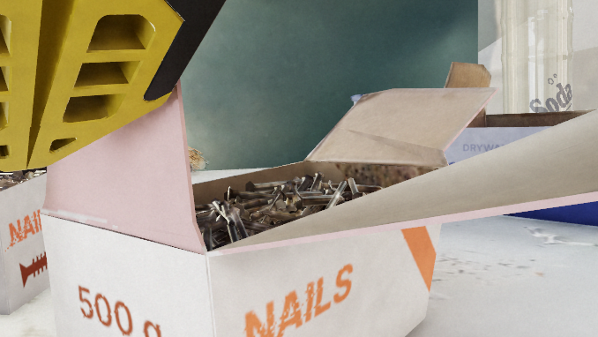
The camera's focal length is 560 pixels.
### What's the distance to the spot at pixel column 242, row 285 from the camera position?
about 5 inches

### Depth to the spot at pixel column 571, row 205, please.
about 14 inches

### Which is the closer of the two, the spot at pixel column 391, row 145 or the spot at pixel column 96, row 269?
the spot at pixel column 96, row 269

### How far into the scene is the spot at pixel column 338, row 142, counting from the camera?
about 10 inches

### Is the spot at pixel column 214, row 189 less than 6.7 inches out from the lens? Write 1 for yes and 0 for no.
0

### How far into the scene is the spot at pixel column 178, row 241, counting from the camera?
about 5 inches

